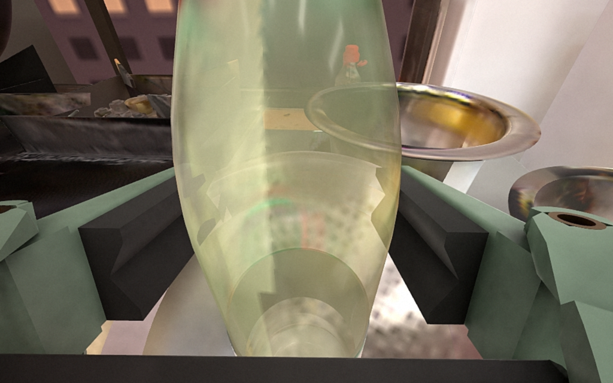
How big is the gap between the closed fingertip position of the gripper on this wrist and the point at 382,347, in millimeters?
146

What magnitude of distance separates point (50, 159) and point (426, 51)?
34.90 inches

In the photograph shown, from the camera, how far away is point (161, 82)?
49.7 cm

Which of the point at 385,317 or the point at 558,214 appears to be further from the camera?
the point at 385,317

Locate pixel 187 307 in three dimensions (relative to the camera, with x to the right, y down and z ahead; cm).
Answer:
(-8.6, 8.4, 18.2)

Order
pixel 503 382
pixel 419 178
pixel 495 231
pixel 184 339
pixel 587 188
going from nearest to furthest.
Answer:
1. pixel 503 382
2. pixel 495 231
3. pixel 419 178
4. pixel 184 339
5. pixel 587 188

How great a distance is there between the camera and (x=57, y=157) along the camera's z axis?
32.8 centimetres

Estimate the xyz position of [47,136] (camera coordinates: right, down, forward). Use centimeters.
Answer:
(-33.2, -7.0, 32.3)

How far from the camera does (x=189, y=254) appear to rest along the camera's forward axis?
0.072m

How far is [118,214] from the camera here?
5.1 cm

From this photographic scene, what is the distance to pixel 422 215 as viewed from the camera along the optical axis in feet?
0.179

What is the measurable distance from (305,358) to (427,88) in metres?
0.470

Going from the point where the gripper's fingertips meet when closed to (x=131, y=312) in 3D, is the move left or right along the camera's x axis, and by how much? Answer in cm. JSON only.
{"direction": "left", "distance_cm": 3.1}

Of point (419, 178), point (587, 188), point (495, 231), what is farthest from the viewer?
point (587, 188)

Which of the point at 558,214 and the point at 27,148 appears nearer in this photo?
the point at 558,214

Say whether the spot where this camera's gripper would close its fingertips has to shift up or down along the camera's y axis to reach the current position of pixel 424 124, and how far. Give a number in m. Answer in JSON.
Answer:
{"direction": "up", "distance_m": 0.113}

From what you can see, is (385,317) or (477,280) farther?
(385,317)

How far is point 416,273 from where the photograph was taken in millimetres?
60

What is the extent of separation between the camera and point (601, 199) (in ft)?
0.937

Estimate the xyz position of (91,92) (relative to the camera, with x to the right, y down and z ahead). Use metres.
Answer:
(-0.367, -0.170, 0.432)

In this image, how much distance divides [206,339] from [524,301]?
0.196 metres

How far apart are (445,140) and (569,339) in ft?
1.470

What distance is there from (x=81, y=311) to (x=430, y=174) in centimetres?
28.9

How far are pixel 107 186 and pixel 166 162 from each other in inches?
2.56

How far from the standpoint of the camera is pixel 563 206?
289mm

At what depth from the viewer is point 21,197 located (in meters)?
0.258

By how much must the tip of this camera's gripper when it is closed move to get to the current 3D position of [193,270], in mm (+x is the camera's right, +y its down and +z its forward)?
(-83, 61, 93)
